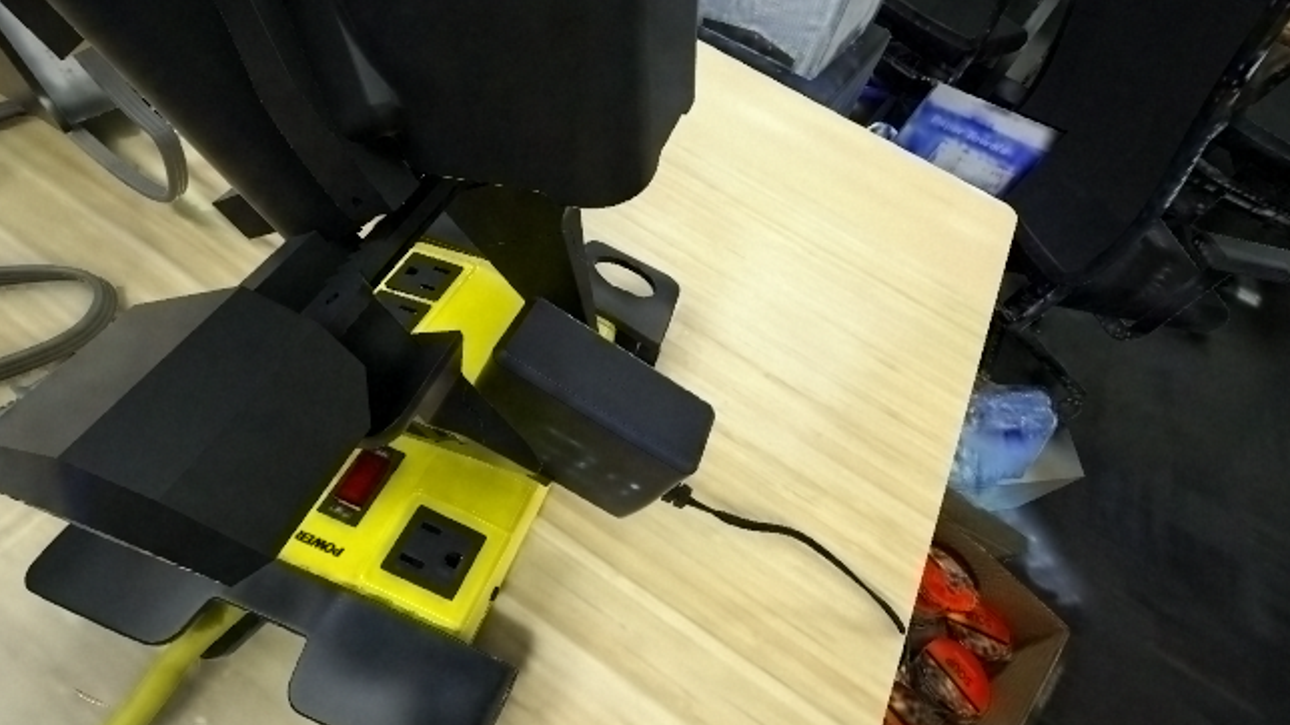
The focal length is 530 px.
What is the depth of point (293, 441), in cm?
8.4
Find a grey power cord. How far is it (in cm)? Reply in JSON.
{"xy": [53, 349], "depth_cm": 24.0}
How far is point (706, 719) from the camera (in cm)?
22.1
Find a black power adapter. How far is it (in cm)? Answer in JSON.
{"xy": [573, 405], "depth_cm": 16.1}
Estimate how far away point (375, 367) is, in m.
0.106
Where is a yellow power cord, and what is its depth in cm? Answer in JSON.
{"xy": [179, 651], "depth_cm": 17.8}
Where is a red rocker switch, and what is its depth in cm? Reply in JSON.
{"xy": [361, 473], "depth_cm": 20.0}
